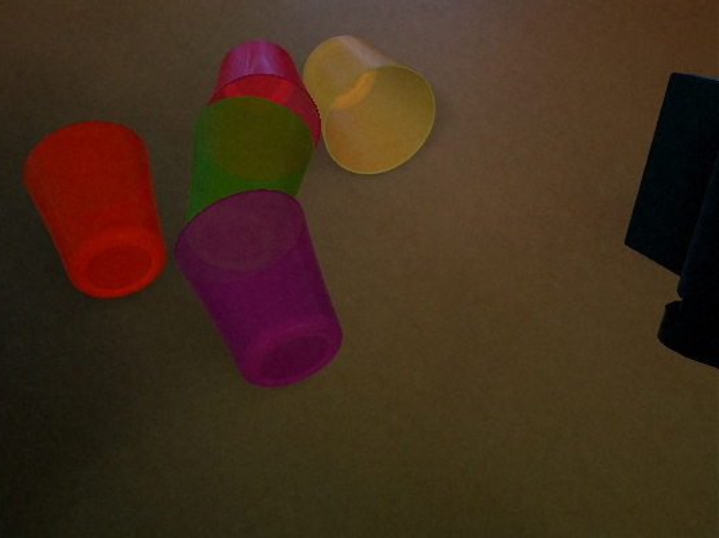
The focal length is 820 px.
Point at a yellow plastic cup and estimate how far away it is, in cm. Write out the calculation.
Position in the image: (377, 112)
Opposite edges: (350, 36), (396, 166)
Span in pixels = sqrt((396 - 350)**2 + (166 - 36)**2) = 138 px
Real span ~ 9.2 cm
Depth = focal length * real span / span in pixels = 820 * 9.2 / 138 = 54.7 cm
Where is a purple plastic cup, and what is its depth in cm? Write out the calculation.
Position in the image: (274, 275)
Opposite edges: (226, 196), (288, 384)
Span in pixels = sqrt((288 - 226)**2 + (384 - 196)**2) = 198 px
Real span ~ 9.9 cm
Depth = focal length * real span / span in pixels = 820 * 9.9 / 198 = 41.0 cm
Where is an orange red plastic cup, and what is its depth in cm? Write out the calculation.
Position in the image: (99, 161)
Opposite edges: (66, 125), (143, 287)
Span in pixels = sqrt((143 - 66)**2 + (287 - 125)**2) = 179 px
Real span ~ 10.0 cm
Depth = focal length * real span / span in pixels = 820 * 10.0 / 179 = 45.8 cm
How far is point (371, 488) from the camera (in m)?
0.38
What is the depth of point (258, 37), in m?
0.66
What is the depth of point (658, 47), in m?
0.63
